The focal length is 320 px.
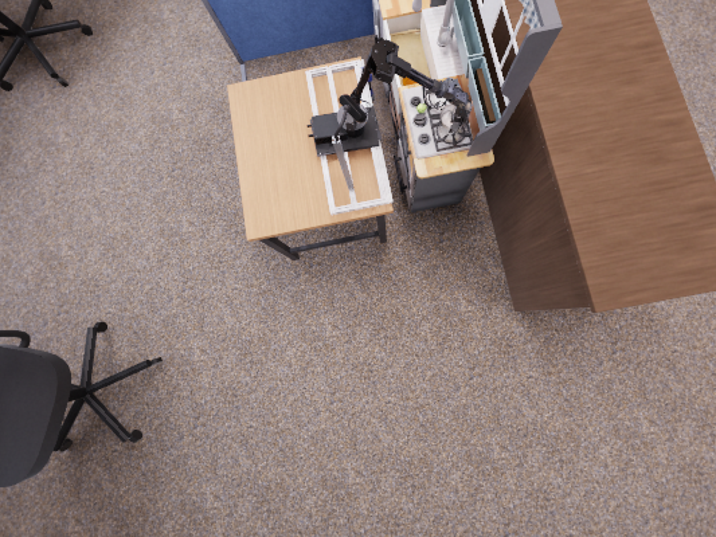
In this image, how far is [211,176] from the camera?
187.7 centimetres

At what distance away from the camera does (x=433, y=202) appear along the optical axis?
5.293 ft

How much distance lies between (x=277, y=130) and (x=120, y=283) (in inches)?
50.49

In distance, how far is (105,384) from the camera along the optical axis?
1.633 meters

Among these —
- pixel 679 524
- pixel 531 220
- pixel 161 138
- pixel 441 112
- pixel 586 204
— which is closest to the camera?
pixel 586 204

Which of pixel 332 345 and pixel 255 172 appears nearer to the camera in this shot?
pixel 255 172

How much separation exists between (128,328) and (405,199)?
1630 millimetres

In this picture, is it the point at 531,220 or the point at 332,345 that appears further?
the point at 332,345

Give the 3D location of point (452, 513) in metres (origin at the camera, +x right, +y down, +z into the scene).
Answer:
(0.440, 1.136, 1.477)

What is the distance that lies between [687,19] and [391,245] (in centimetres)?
210.4

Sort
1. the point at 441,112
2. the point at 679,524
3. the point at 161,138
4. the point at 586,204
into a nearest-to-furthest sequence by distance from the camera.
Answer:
1. the point at 586,204
2. the point at 441,112
3. the point at 679,524
4. the point at 161,138

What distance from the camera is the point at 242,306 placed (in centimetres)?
173.9

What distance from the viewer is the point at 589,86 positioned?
40.29 inches

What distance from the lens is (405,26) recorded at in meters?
1.364

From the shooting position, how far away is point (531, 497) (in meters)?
1.449

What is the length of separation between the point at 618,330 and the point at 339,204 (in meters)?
1.482

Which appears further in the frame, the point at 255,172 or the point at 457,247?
the point at 457,247

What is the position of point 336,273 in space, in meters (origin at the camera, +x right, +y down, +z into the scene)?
(-0.108, 0.024, 1.712)

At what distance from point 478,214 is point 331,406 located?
124.2 centimetres

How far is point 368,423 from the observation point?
1579 millimetres

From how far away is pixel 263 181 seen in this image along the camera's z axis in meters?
1.257

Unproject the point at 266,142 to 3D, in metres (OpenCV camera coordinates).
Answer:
(-0.352, -0.491, 1.281)

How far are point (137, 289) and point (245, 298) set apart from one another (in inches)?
23.69
